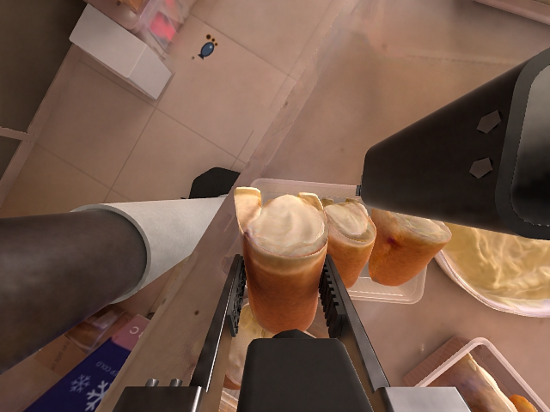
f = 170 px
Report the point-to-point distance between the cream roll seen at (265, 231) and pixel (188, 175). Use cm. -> 118.4
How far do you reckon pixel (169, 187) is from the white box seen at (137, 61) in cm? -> 66.3
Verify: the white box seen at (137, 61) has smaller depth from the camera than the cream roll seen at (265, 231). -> no
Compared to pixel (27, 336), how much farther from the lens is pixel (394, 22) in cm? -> 4.9
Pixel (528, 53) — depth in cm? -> 21.1
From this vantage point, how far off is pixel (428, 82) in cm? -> 21.4
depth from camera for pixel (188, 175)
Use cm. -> 112.1
